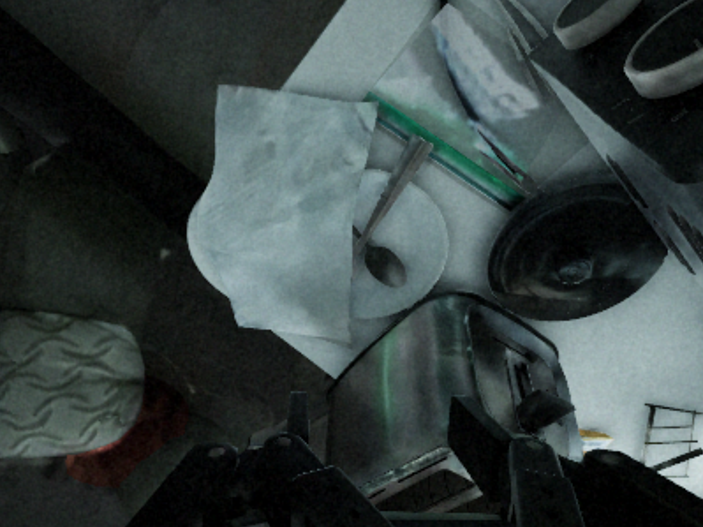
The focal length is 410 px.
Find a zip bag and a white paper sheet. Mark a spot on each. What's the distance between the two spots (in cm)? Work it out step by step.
Zip bag: at (511, 115), depth ~ 31.7 cm
White paper sheet: at (282, 198), depth ~ 37.5 cm
Offset in the image plane ~ 18.8 cm
Depth offset = 37.5 - 31.7 = 5.8 cm
Straight-line distance = sqrt(offset in the image plane**2 + depth offset**2) = sqrt(18.8**2 + 5.8**2) = 19.7 cm
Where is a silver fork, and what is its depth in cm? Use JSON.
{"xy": [418, 145], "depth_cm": 33.6}
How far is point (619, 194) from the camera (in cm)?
33.5
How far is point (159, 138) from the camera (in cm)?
116.5
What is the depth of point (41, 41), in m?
1.059
